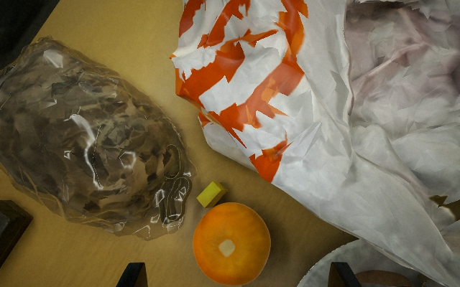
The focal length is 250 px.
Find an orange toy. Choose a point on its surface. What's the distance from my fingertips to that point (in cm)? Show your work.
Where the fingertips would meet: at (236, 258), depth ~ 13.1 cm
Orange toy: at (233, 258), depth ~ 21.9 cm
Forward = object depth - fingertip depth = 21.9 - 13.1 = 8.8 cm
Right of the fingertips ~ -0.1 cm
Down from the fingertips ~ 4.1 cm
Straight-line distance = sqrt(forward**2 + right**2 + down**2) = sqrt(8.8**2 + (-0.1)**2 + 4.1**2) = 9.7 cm
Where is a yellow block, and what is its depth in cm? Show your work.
Pixel: (218, 192)
Opposite edges: (202, 204), (221, 184)
Size in the image = sqrt((221 - 202)**2 + (204 - 184)**2) = 28 px
True size ~ 3.2 cm
Depth = focal length * true size / size in the image = 250 * 3.2 / 28 = 28.6 cm
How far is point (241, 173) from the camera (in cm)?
29.4
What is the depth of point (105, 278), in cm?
29.4
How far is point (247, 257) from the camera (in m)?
0.22
